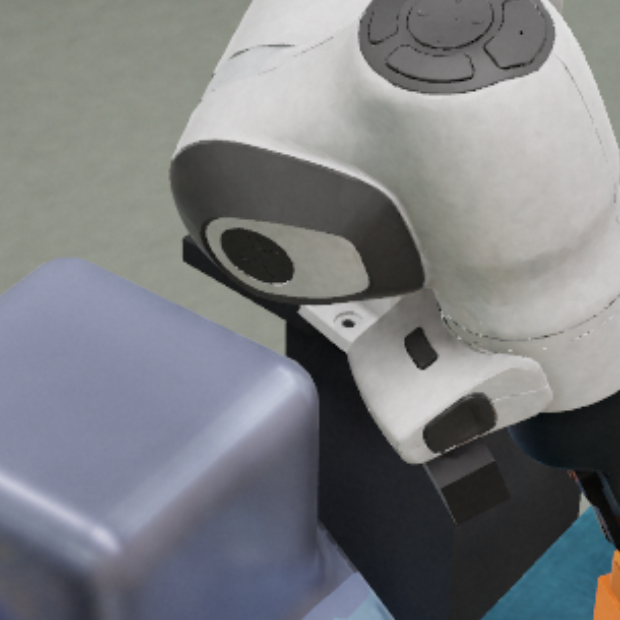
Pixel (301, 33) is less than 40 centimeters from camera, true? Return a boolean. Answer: False
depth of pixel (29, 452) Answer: Approx. 134.3 centimeters.
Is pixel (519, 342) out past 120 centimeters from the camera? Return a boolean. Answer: False
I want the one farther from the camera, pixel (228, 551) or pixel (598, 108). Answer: Pixel (228, 551).
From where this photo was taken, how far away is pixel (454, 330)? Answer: Approx. 98.3 centimeters.
